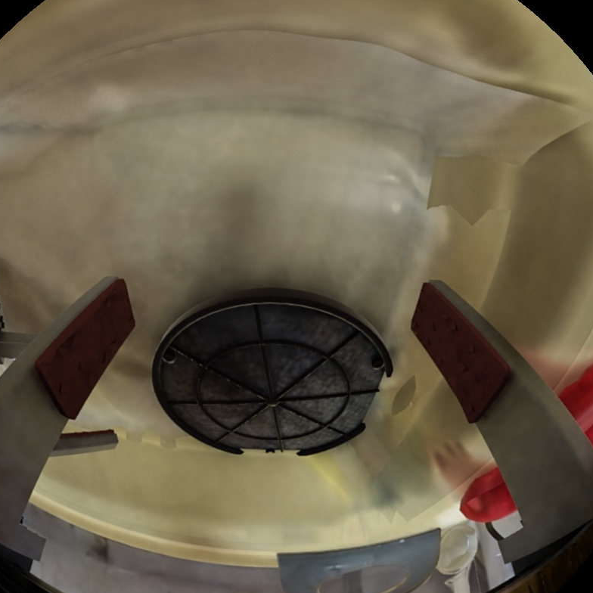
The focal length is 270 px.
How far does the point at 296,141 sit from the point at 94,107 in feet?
0.320

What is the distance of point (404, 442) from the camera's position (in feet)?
0.508

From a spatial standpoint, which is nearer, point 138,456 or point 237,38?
point 237,38

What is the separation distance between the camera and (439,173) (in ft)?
0.366

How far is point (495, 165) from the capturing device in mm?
83

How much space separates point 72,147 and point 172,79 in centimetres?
7.0

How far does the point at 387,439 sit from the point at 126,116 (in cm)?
25.3

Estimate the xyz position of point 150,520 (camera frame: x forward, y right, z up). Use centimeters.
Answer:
(15.4, -12.7, -19.7)

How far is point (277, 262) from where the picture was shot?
0.447 feet

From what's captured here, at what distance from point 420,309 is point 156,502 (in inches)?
10.06

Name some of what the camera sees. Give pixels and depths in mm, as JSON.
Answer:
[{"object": "grey squeegee", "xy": [307, 580], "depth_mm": 144}, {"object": "round black disc", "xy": [329, 382], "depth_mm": 173}]

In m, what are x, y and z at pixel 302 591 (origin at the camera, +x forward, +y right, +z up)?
(0.137, 0.011, -0.261)

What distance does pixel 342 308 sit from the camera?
0.467 feet

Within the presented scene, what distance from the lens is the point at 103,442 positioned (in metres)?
0.093

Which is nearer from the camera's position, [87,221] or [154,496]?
[87,221]

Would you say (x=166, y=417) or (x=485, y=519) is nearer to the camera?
(x=485, y=519)

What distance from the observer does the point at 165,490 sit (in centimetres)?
17.6

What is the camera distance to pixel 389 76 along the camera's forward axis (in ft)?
0.238
